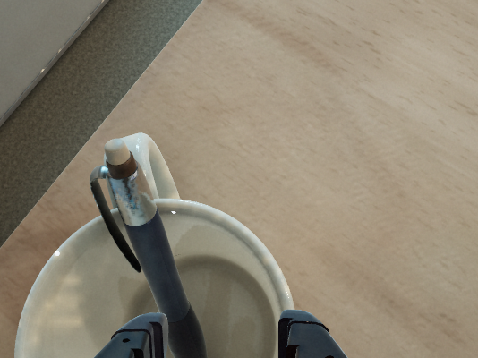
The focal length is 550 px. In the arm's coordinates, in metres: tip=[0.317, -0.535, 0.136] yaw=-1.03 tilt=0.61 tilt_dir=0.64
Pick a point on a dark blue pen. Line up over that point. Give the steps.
Dark blue pen: at (135, 214)
Going straight down, the gripper lands at: (246, 326)
Error right in the image ≈ -0.024 m
Error up in the image ≈ 0.028 m
Image right, in the arm's axes = (cos(yaw), sin(yaw)) = (cos(-1.03), sin(-1.03)) = (0.515, -0.857)
Image up, in the arm's axes = (-sin(yaw), cos(yaw)) = (0.857, 0.515)
Move = error right × image right + error up × image up = -0.024 × (0.515, -0.857) + 0.028 × (0.857, 0.515) = (0.012, 0.035) m
Goal = tip + move = (0.317, -0.535) + (0.012, 0.035) = (0.329, -0.500) m
Distance to move = √(0.012² + 0.035²) = 0.037 m
Lined up before moving (within 0.02 m)? 0.037 ≥ 0.02, so no
